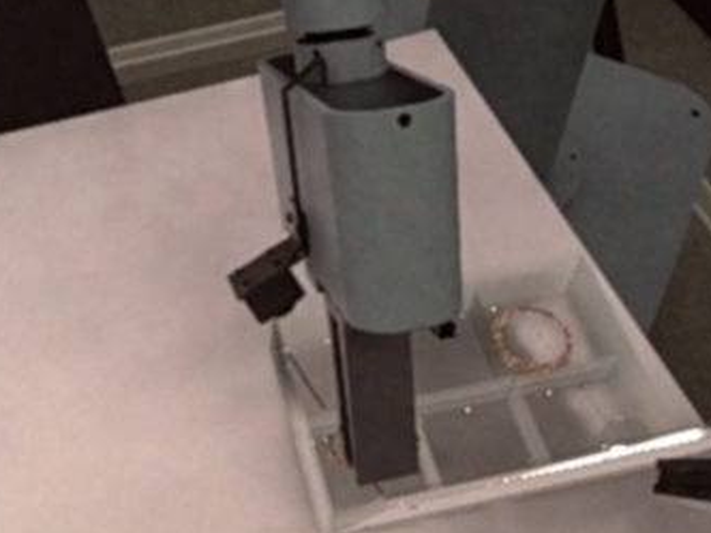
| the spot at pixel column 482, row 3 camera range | 0.941 m |
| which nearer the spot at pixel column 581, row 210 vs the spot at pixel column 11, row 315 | the spot at pixel column 11, row 315 |
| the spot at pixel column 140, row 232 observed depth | 0.617 m |
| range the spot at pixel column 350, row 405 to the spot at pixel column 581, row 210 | 0.778 m |
